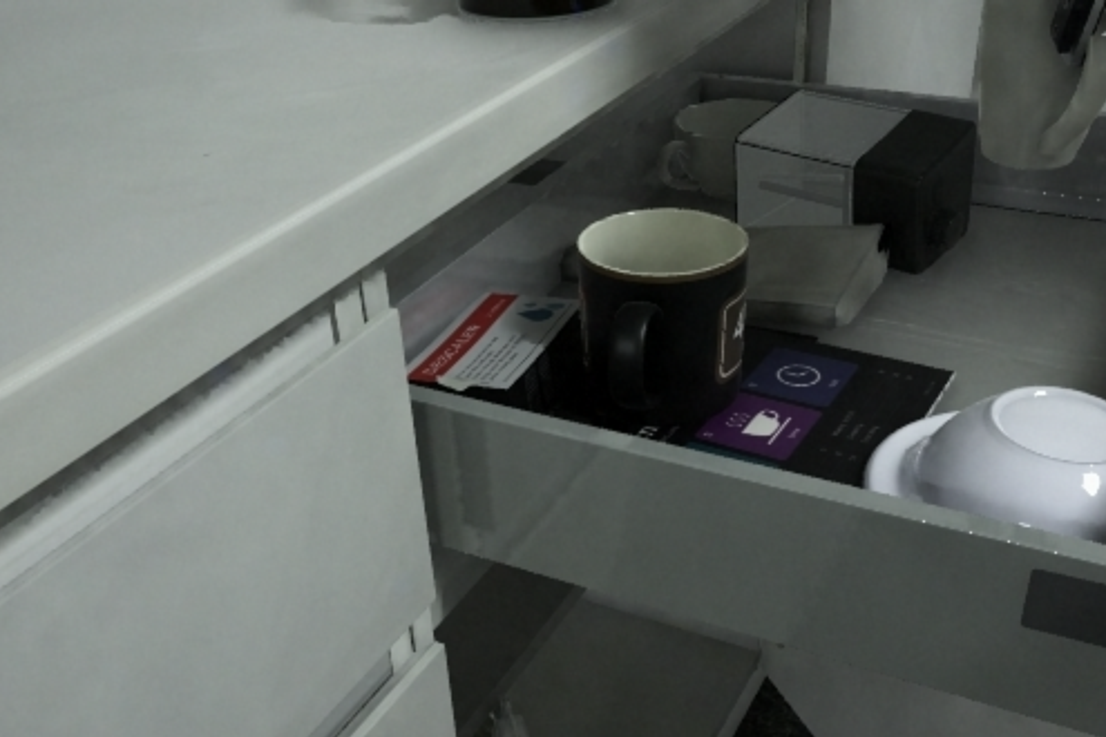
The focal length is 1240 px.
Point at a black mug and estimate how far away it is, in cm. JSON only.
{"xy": [633, 327], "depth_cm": 60.1}
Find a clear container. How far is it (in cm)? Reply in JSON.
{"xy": [801, 141], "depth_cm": 84.2}
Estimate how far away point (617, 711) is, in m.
1.265
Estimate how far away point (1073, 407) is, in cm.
58.5
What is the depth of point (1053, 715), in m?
0.512
